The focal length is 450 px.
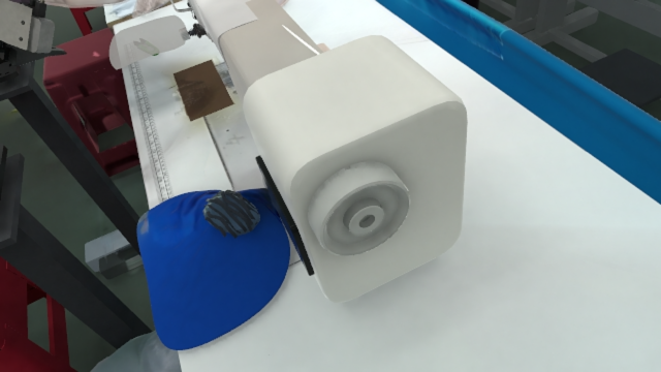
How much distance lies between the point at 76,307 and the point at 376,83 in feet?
2.606

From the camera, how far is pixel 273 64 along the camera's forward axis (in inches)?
17.19

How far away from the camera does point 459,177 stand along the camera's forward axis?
16.24 inches

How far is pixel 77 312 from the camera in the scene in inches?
34.79

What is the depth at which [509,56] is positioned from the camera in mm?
815

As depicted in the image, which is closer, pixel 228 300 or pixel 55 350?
pixel 228 300

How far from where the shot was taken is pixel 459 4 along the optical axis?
35.11 inches

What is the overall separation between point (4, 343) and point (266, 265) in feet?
2.483

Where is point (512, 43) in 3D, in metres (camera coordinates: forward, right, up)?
(0.785, 0.316, 0.246)

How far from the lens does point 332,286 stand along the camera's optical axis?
441mm

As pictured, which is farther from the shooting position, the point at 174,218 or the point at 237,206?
the point at 174,218

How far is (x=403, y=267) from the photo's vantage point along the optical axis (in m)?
0.473

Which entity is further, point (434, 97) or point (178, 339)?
point (178, 339)

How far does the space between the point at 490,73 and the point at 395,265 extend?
576 mm

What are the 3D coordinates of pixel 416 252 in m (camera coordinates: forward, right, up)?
(0.466, 0.089, -0.069)

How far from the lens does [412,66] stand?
38.5cm

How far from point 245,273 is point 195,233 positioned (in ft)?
0.319

